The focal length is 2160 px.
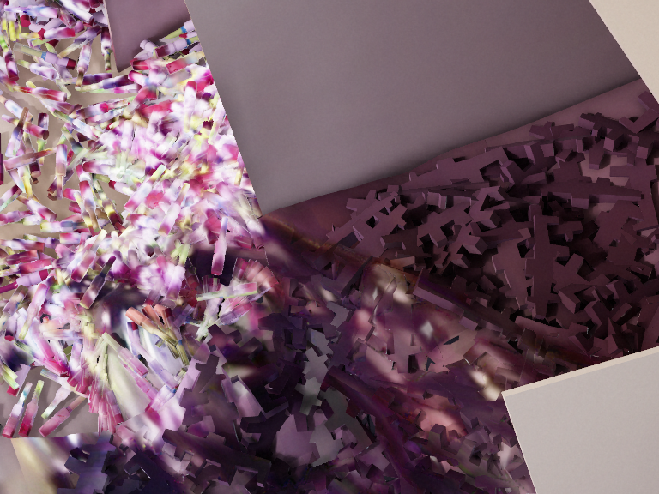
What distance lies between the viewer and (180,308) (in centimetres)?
197.9

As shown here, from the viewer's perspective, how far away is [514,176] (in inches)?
78.57

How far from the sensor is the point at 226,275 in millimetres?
1983

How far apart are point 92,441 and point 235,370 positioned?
0.166 metres

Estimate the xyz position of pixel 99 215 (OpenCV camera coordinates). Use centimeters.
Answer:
(-22.4, -3.1, 209.9)

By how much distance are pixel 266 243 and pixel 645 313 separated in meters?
0.352

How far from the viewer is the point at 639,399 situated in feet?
4.637

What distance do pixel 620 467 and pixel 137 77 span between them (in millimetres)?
834

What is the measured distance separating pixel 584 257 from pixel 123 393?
44.3 centimetres

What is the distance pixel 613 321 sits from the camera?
1.902 m

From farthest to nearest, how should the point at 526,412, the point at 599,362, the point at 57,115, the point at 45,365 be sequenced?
1. the point at 57,115
2. the point at 45,365
3. the point at 599,362
4. the point at 526,412

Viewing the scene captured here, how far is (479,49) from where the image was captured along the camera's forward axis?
1.888 meters

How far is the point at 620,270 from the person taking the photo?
1.937 meters

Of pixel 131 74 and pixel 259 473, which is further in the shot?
pixel 131 74

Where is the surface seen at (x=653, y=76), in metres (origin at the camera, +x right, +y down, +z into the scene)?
(0.217, -0.114, 1.447)

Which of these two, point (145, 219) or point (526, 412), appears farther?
point (145, 219)

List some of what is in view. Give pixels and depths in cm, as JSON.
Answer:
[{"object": "pink tube", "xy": [9, 308], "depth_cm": 203.0}, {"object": "dark toy gun", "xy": [226, 458], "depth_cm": 195.1}]

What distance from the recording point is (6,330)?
2.029 m
